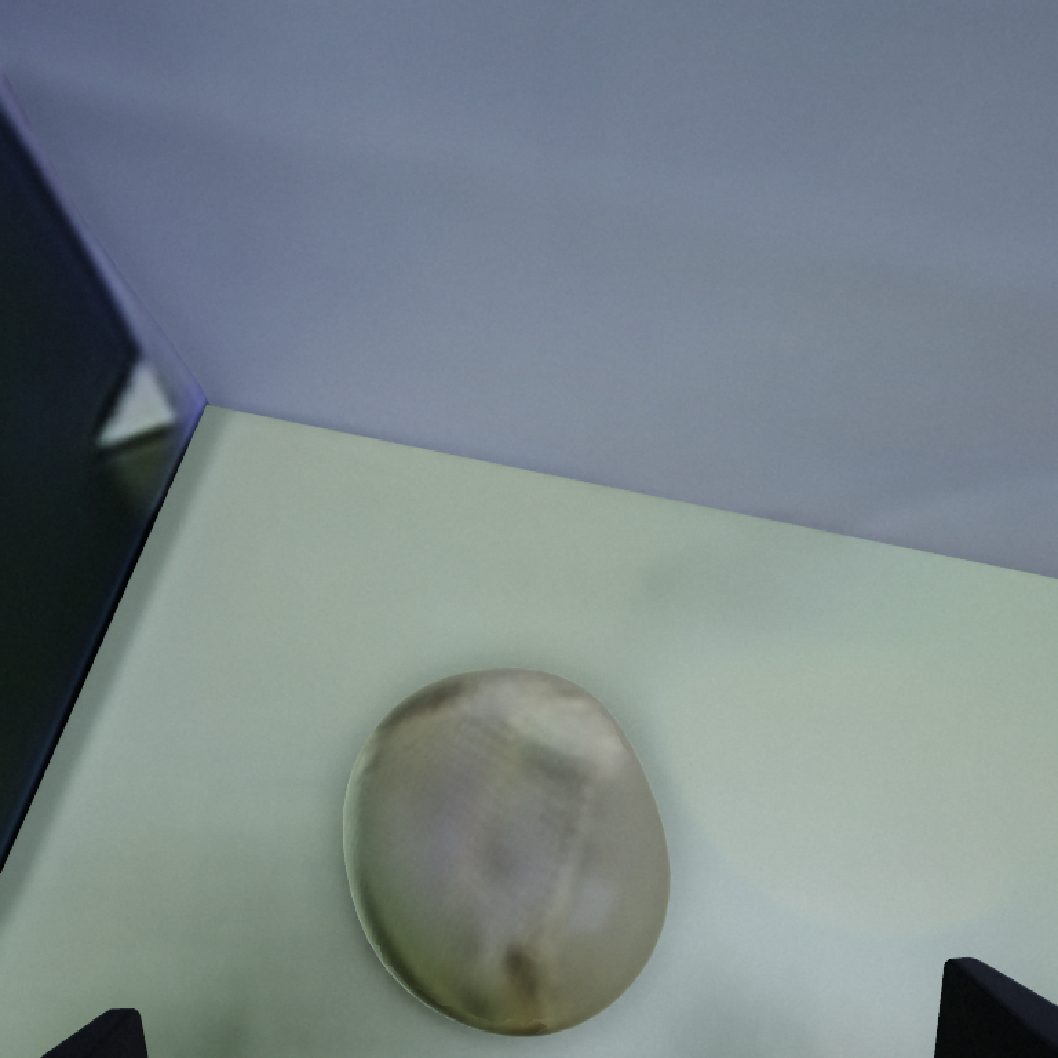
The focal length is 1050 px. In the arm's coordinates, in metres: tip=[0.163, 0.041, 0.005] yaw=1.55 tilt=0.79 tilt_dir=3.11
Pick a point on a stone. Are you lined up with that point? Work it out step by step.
Stone: at (540, 861)
Where the gripper would land if lowered vertically: (540, 1046)
Gap right in the picture ≈ 0.001 m
Gap up in the picture ≈ 0.023 m
Picture right, in the arm's axes = (cos(yaw), sin(yaw)) = (cos(1.55), sin(1.55)) = (0.021, 1.000)
Picture up, in the arm's axes = (-sin(yaw), cos(yaw)) = (-1.000, 0.021)
Move = gap right × picture right + gap up × picture up = 0.001 × (0.021, 1.000) + 0.023 × (-1.000, 0.021) = (-0.023, 0.001) m
Target = tip + move = (0.163, 0.041) + (-0.023, 0.001) = (0.140, 0.042) m
Length of the move = √((-0.023)² + 0.001²) = 0.023 m
Lined up (within 0.02 m)? 0.023 ≥ 0.02, so no
